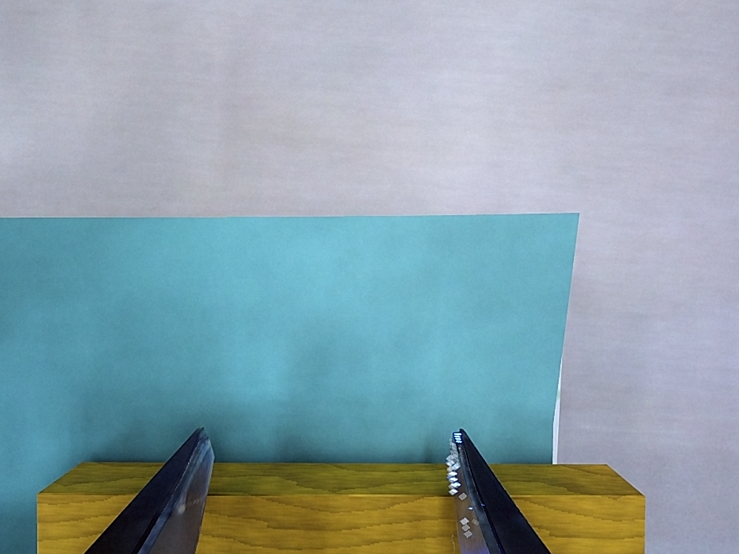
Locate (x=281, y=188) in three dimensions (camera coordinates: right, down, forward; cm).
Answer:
(-4.4, -4.4, 20.8)

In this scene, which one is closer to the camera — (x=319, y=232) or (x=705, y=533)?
(x=319, y=232)

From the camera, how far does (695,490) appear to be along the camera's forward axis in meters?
0.22

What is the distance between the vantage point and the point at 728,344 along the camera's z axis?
0.21 m

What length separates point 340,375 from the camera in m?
0.11

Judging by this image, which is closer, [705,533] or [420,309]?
[420,309]

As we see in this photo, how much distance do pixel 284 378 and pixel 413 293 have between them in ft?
0.14

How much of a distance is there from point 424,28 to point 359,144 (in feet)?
0.21

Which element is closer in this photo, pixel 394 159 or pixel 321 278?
pixel 321 278

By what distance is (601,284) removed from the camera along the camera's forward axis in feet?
0.69

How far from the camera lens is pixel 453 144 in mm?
208

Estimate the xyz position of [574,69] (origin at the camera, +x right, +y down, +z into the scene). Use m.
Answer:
(0.100, -0.102, 0.207)

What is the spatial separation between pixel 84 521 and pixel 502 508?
9.2cm

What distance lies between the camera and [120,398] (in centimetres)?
11.3

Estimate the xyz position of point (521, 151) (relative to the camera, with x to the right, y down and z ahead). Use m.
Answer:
(0.075, -0.062, 0.209)

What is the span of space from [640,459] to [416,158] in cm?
18.6

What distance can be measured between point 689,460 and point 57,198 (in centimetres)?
34.0

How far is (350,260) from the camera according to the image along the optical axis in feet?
0.36

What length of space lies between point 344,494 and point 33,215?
21.0 cm

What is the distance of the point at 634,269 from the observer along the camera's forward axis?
0.694 ft

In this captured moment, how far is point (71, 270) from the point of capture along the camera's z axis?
111 millimetres
